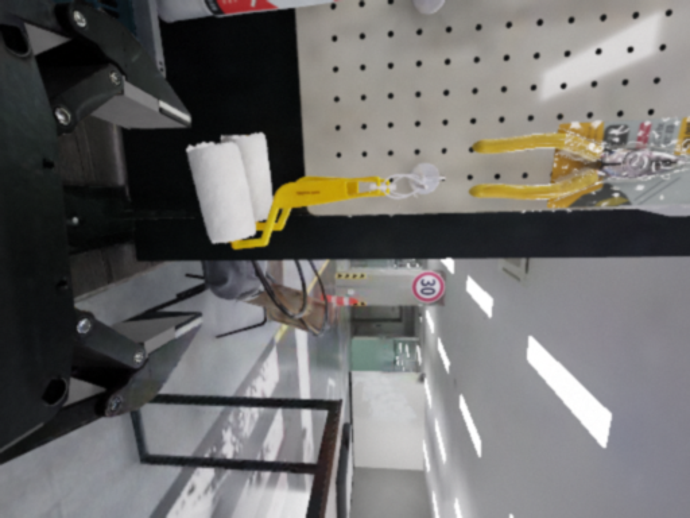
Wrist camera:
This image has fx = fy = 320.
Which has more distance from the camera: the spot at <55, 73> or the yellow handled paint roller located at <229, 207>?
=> The yellow handled paint roller located at <229, 207>.
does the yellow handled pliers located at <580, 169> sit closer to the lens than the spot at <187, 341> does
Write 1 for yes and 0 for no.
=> 0
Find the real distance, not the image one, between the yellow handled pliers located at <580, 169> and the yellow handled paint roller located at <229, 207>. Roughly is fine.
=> Approximately 29 cm.
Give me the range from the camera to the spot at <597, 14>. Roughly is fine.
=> Approximately 31 cm.
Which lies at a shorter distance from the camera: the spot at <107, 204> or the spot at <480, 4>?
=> The spot at <480, 4>.
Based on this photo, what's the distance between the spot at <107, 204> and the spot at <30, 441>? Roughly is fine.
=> Approximately 42 cm.
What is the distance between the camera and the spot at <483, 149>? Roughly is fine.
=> Approximately 27 cm.
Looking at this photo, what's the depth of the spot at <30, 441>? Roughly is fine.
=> Approximately 8 cm.
